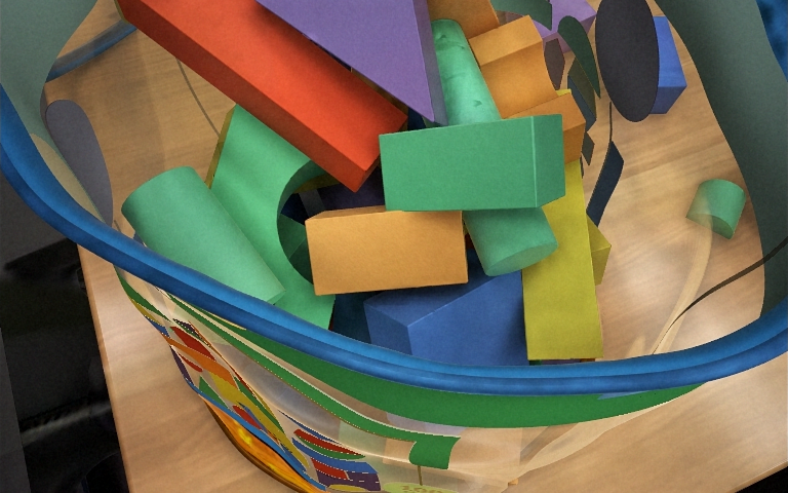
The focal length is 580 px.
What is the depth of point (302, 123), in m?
0.27
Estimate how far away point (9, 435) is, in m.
1.33
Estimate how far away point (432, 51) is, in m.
0.27
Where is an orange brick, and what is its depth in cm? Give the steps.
Pixel: (411, 248)
Edges: (308, 253), (464, 240)
Apparent size = sqrt((464 - 308)^2 + (253 - 240)^2) = 157 px
Actual size ≈ 7.4 cm
Distance from the camera = focal length * actual size / apparent size = 580 * 7.4 / 157 = 27.3 cm
